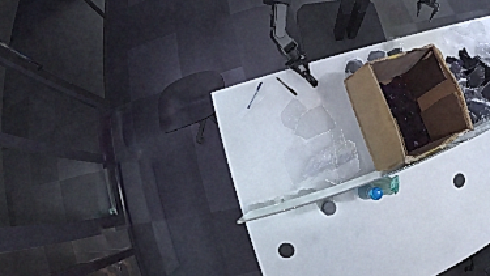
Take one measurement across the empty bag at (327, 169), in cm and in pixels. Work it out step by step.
Real span ≈ 22.9 cm
Edges: (308, 181), (356, 152)
Span in the image = √((356 - 308)² + (181 - 152)²) = 56 px
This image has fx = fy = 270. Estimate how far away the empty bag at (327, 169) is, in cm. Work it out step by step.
Depth = focal length · real span / span in the image = 270 · 22.9 / 56 = 110.4 cm
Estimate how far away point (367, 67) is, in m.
0.95
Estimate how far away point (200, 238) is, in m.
1.77
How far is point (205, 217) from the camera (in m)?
1.81
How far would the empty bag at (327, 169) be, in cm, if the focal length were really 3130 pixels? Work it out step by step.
Depth = focal length · real span / span in the image = 3130 · 22.9 / 56 = 1279.9 cm
